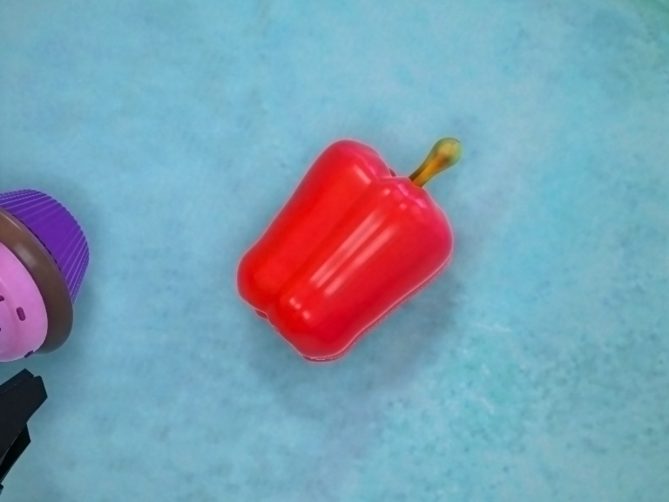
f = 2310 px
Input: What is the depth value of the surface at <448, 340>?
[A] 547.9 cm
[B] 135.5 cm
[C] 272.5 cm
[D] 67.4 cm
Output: D
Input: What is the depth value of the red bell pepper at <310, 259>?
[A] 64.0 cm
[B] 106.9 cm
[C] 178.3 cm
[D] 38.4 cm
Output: A
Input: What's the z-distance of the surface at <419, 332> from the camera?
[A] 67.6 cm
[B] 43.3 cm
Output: A
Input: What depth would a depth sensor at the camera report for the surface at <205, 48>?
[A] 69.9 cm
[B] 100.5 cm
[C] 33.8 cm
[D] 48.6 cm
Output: A
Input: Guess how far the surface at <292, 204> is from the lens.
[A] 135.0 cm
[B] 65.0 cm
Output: B
